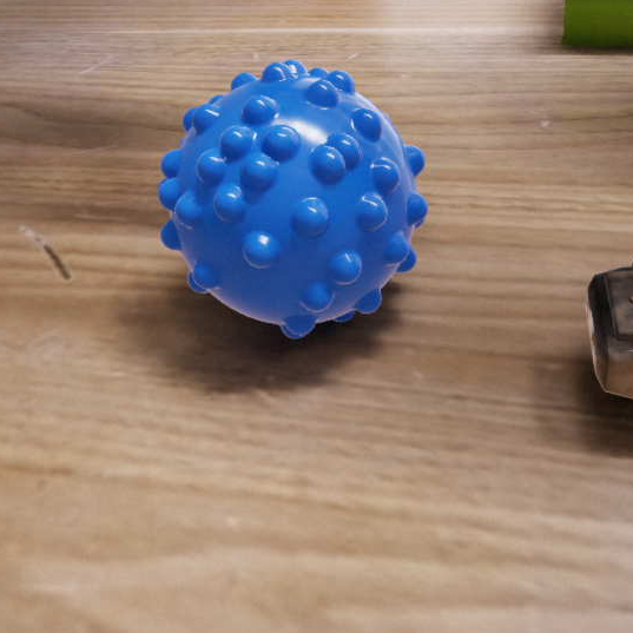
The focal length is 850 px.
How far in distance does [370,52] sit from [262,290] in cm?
18.3

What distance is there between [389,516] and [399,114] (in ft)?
0.543

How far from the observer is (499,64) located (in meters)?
0.307

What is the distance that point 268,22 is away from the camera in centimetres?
37.0

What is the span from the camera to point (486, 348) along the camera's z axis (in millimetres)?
193

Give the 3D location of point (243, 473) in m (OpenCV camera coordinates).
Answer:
(-0.015, 0.032, 0.173)

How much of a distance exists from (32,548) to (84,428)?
0.032m

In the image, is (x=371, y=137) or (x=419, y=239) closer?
(x=371, y=137)

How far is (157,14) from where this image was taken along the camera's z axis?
39.7cm

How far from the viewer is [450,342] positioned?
19.6cm

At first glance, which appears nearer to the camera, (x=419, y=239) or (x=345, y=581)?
(x=345, y=581)

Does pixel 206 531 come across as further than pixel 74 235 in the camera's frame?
No

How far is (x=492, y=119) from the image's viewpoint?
276 mm

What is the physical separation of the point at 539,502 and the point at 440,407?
0.031 meters

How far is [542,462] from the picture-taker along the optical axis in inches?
6.51

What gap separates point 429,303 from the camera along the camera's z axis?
20.7 cm

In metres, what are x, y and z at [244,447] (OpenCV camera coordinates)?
(-0.015, 0.028, 0.178)
